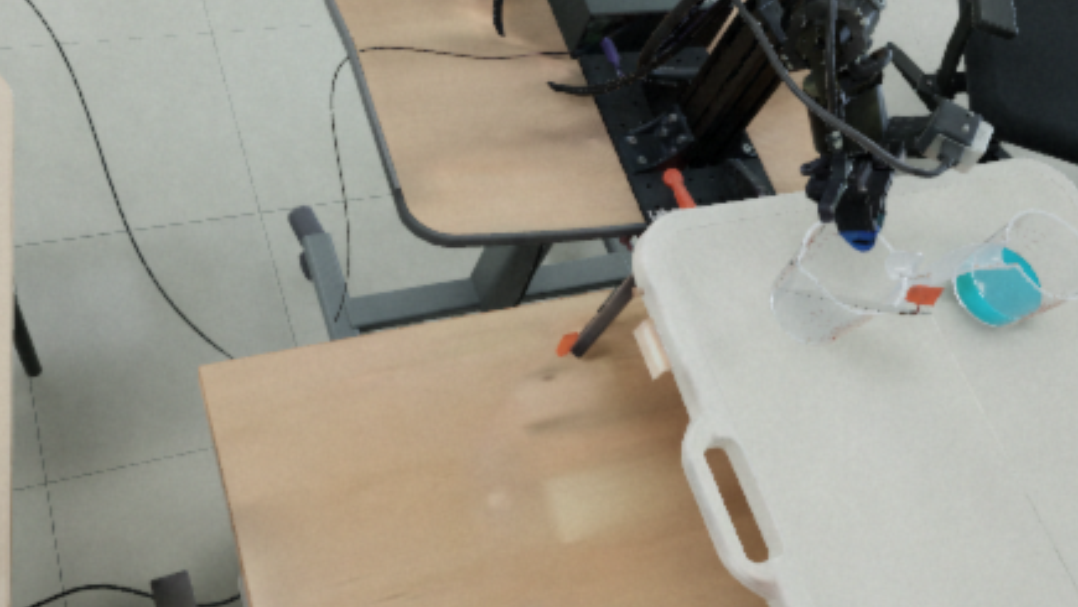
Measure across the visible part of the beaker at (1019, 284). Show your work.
Real span ≈ 8.2 cm
Edges: (991, 235), (1036, 314)
Span in the image = √((1036 − 991)² + (314 − 235)²) = 91 px
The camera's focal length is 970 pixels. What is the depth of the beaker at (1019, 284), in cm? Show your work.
Distance = focal length × real span ÷ span in the image = 970 × 8.2 ÷ 91 = 87.4 cm
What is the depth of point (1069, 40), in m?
2.03
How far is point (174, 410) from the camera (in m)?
1.70
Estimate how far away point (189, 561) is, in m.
1.60
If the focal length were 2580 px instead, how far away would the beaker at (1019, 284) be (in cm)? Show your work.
Distance = focal length × real span ÷ span in the image = 2580 × 8.2 ÷ 91 = 232.5 cm
